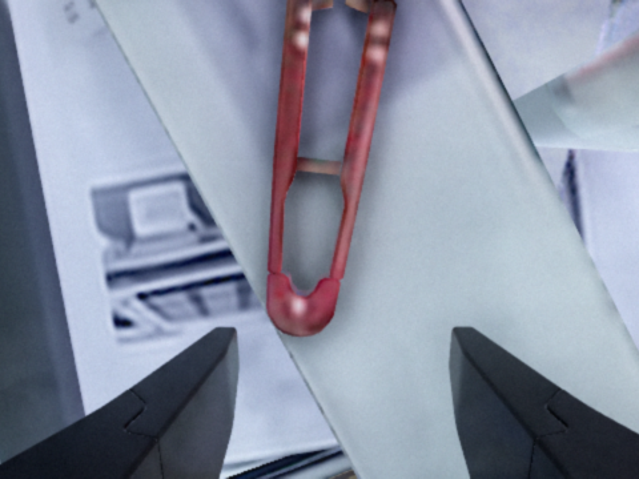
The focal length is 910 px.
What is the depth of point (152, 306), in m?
0.37
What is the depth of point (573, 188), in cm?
37.1
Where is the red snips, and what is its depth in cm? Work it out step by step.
Position in the image: (300, 306)
Edges: (273, 162), (366, 170)
Apparent size = sqrt((366 - 273)^2 + (170 - 162)^2) = 93 px
True size: about 2.0 cm
Depth = focal length * true size / apparent size = 910 * 2.0 / 93 = 19.6 cm
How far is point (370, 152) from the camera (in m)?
0.21
